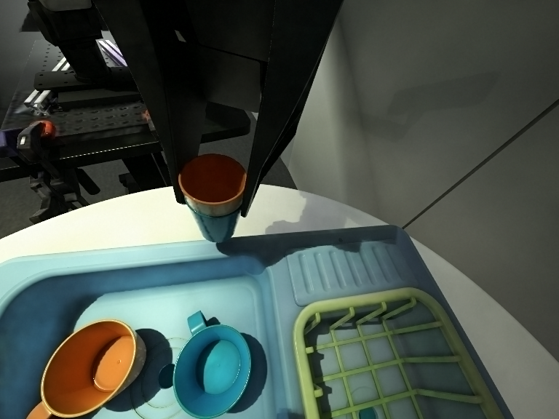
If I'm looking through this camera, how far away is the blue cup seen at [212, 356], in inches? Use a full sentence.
The distance between the lens and the blue cup seen at [212, 356] is 7.8 inches.
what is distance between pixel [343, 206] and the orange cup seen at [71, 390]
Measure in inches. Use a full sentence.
As the crow flies, pixel [343, 206] to the orange cup seen at [71, 390] is 15.0 inches.
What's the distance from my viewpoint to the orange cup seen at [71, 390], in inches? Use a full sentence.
The z-distance from the camera to the orange cup seen at [71, 390] is 6.3 inches.
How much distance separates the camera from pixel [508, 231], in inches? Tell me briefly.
The camera depth at pixel [508, 231] is 21.3 inches.
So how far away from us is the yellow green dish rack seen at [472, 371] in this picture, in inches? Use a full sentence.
Looking through the camera, the yellow green dish rack seen at [472, 371] is about 6.4 inches away.
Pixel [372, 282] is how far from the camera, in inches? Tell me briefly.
The range from the camera to pixel [372, 282] is 7.8 inches.
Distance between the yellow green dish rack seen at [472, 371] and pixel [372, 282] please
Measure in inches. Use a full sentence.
Measured point to point, the yellow green dish rack seen at [472, 371] and pixel [372, 282] are 3.6 inches apart.
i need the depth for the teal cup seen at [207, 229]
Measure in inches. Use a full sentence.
In this image, the depth of the teal cup seen at [207, 229] is roughly 5.9 inches.
